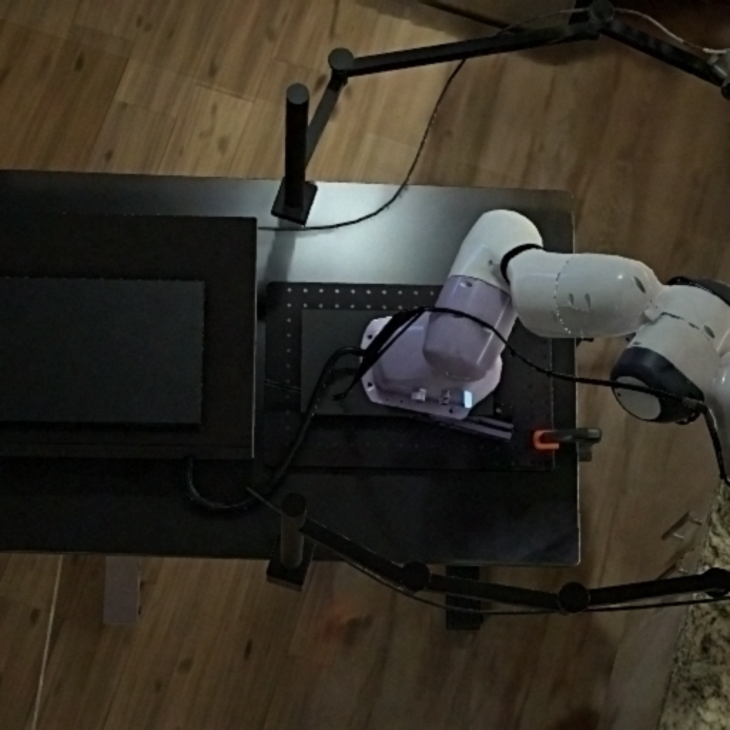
farther from lens, the spot at [548, 351] or the spot at [615, 288]	The spot at [548, 351]
real distance the spot at [715, 382] to the flat black panel @ [97, 364]	97 centimetres
the flat black panel @ [97, 364] z distance from camera	256 centimetres
the spot at [352, 610] behind the spot at [715, 382] (depth)	139 centimetres
nearer to lens (the spot at [158, 575] / the spot at [7, 454])	The spot at [7, 454]
viewer distance to the spot at [518, 196]	279 centimetres
the spot at [7, 454] to the spot at [518, 196] dist	93 centimetres
